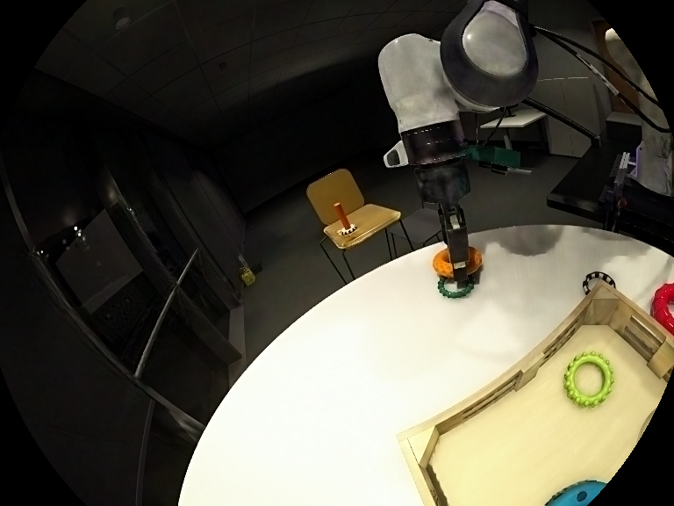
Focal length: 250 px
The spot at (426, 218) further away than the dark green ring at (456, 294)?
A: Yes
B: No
A
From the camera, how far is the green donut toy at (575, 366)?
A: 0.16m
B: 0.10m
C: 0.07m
A
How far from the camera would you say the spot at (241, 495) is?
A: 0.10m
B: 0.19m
B
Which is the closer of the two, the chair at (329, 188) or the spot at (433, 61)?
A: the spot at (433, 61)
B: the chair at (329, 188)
A
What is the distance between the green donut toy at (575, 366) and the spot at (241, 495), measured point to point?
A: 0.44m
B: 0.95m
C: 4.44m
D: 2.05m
A
